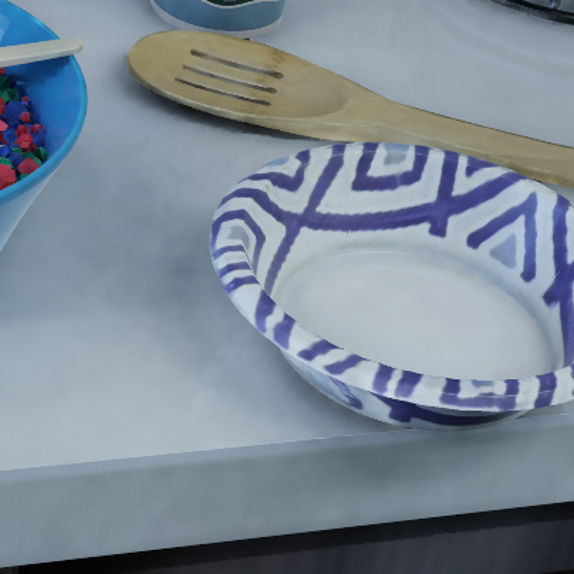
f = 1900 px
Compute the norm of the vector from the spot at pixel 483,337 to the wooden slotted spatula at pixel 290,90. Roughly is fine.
7 in

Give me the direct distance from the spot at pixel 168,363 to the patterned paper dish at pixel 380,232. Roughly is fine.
4 in

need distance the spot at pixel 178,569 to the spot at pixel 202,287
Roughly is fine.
4 in

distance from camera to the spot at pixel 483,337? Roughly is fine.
27 in

